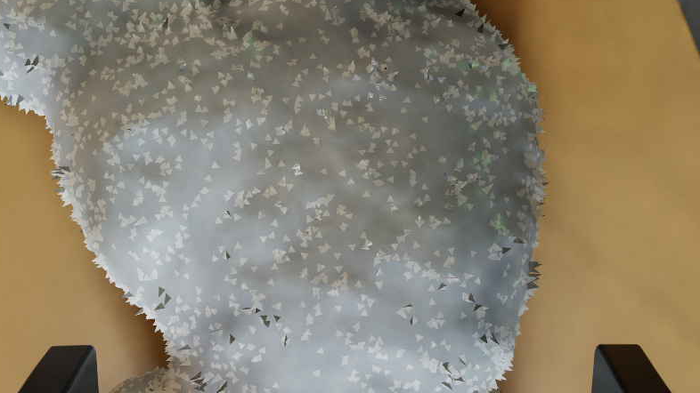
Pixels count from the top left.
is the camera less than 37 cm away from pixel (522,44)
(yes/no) yes
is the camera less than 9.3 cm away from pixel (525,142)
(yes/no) no
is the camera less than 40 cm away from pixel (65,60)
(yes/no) yes
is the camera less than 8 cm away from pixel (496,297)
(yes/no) no
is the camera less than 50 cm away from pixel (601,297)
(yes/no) yes
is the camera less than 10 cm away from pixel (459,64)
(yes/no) no
